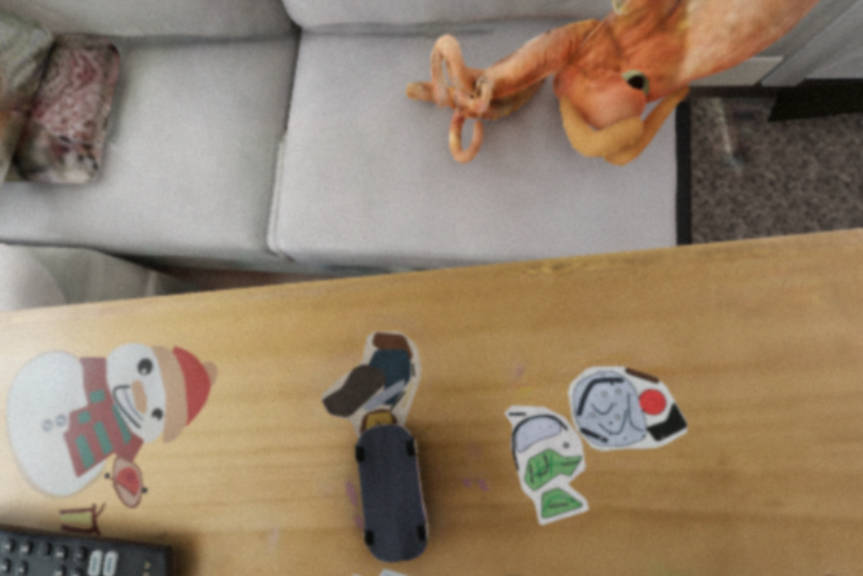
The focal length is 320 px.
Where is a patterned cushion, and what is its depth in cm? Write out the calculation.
Position in the image: (86, 65)
Edge pixels: (48, 183), (98, 37)
Span in pixels = sqrt((98 - 48)^2 + (183 - 37)^2) = 154 px
Physical span: about 38.1 cm
Distance from the camera = focal length * physical span / span in pixels = 320 * 38.1 / 154 = 79.2 cm
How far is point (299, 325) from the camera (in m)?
0.197
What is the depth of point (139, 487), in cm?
19.6
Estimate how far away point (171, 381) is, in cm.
20.1
